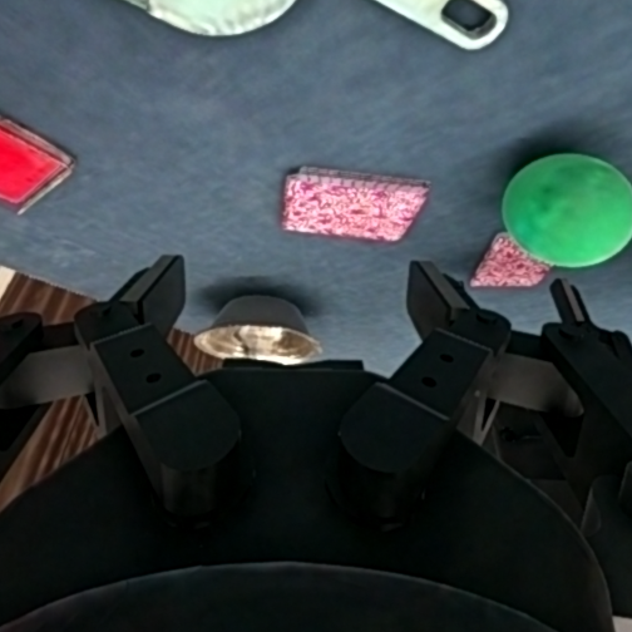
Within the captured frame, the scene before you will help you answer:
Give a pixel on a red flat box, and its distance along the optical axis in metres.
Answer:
(16, 172), 0.218 metres

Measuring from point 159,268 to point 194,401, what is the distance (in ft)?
0.242

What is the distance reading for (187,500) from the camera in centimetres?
6.0

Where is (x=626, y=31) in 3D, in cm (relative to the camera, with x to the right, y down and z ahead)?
(13.5, -12.4, 13.3)

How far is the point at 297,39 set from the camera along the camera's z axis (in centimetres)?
13.8

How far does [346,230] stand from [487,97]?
131 millimetres

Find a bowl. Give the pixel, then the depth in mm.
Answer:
[233,331], 474 mm

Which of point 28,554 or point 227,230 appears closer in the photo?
point 28,554

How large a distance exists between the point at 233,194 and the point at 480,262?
0.222 m

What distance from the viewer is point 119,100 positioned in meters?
0.173

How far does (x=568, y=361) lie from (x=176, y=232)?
0.926ft

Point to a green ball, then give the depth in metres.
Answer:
(586, 207), 0.179 metres

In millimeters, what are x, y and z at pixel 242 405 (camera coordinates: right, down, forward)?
(-14, 12, 79)

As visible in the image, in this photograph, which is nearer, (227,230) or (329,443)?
(329,443)

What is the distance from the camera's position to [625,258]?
324 millimetres

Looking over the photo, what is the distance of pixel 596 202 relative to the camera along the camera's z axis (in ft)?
0.584

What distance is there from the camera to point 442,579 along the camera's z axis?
59 millimetres

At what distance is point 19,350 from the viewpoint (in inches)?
3.54

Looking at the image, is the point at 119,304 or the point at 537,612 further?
the point at 119,304

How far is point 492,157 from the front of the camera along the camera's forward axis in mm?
210
